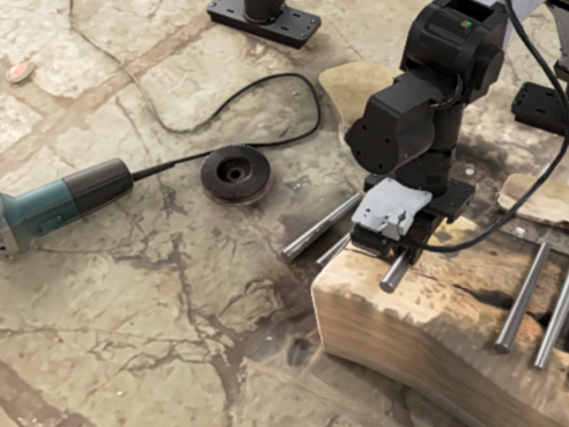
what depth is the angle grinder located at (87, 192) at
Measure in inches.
46.2
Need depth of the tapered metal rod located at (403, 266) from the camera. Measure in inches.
35.5
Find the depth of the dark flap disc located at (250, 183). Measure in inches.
47.5
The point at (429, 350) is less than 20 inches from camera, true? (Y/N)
N
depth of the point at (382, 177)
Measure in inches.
34.3
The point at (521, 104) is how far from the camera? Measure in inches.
50.0
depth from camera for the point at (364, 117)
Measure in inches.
29.5
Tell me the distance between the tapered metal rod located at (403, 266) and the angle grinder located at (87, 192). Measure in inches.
19.5
